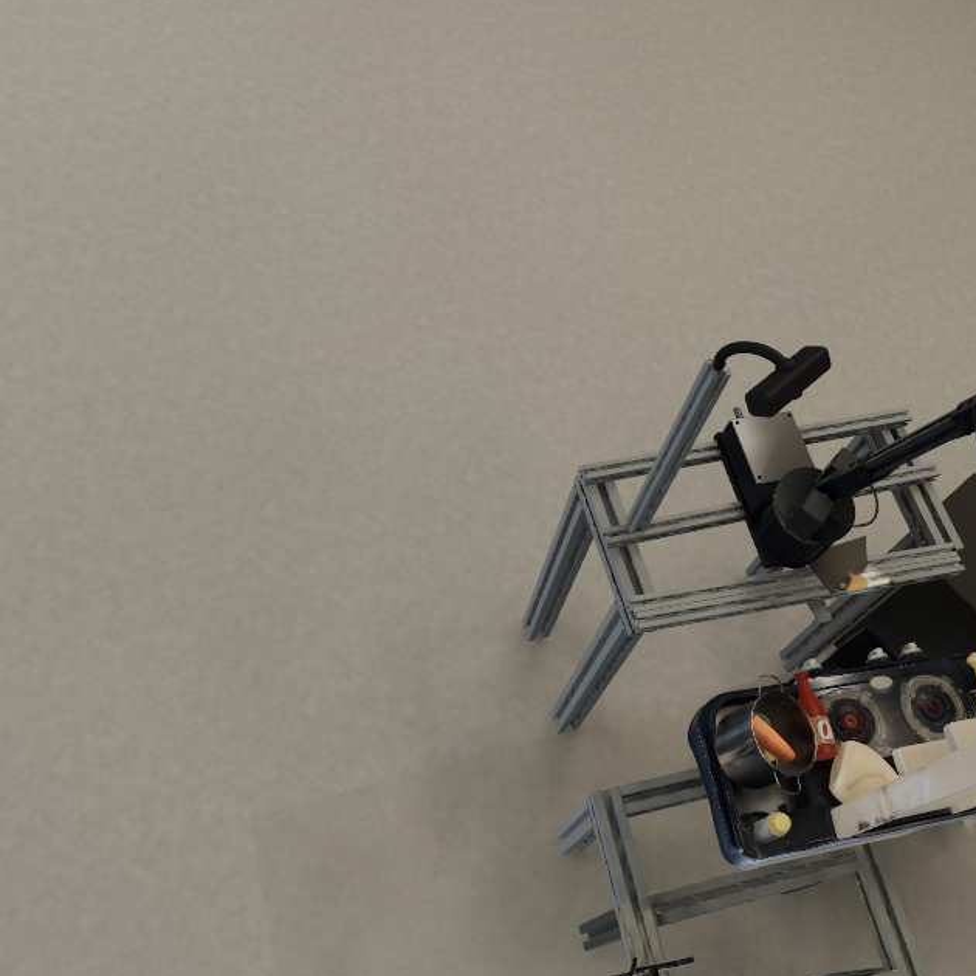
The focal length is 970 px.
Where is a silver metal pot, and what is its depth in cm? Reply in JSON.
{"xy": [736, 764], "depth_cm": 104.0}
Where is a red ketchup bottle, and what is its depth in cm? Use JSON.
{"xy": [801, 680], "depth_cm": 110.7}
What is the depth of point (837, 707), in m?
1.122
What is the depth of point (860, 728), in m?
1.114
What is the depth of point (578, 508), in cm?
124.4
